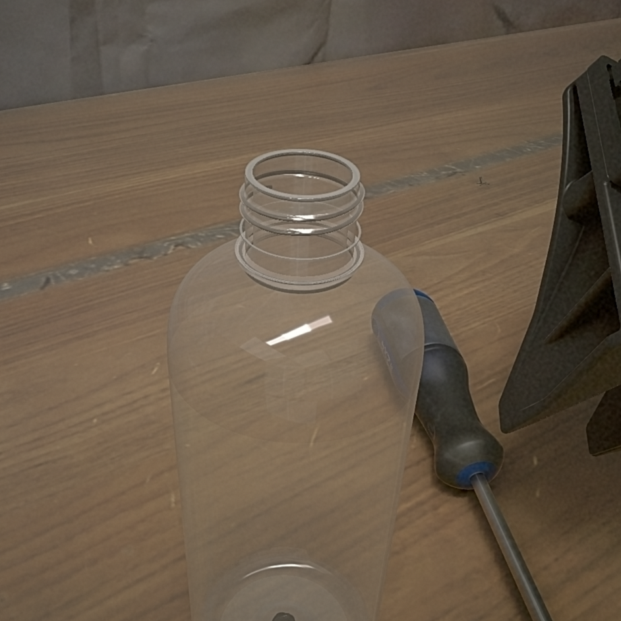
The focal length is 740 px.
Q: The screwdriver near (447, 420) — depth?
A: 307 mm, roughly.
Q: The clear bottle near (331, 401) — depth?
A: 153 mm, roughly.
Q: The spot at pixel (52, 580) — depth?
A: 267 mm, roughly.
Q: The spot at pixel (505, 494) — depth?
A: 309 mm, roughly.
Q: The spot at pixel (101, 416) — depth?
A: 335 mm, roughly.
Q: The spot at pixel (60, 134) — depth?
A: 592 mm, roughly.
